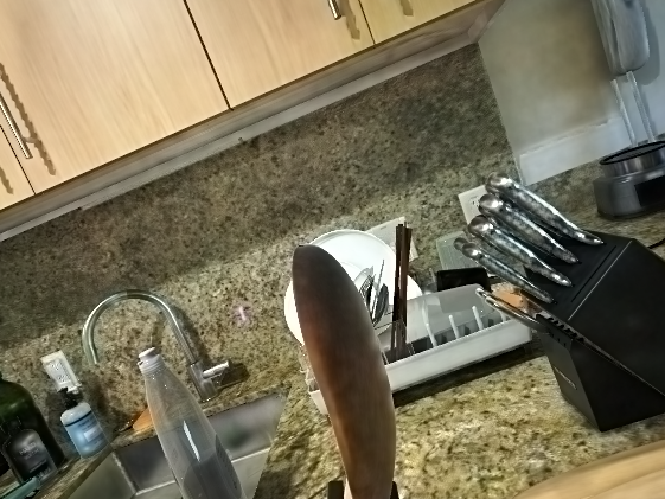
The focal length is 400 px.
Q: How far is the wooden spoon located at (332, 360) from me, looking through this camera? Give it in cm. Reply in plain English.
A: Maybe 11.2 cm.
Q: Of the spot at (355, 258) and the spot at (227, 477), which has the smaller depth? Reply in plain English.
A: Going with the spot at (227, 477).
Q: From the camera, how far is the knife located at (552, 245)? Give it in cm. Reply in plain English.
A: That's 46.4 cm.
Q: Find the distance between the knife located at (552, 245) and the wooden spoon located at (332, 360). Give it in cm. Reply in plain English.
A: Roughly 43.7 cm in a straight line.
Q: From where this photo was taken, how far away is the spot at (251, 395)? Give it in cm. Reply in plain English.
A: Its depth is about 98.9 cm.
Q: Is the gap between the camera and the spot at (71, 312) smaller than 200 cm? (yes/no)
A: yes
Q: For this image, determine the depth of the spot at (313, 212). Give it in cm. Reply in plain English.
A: 103.7 cm from the camera.
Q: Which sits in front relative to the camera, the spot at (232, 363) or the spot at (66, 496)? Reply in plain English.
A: The spot at (66, 496), by the look of it.
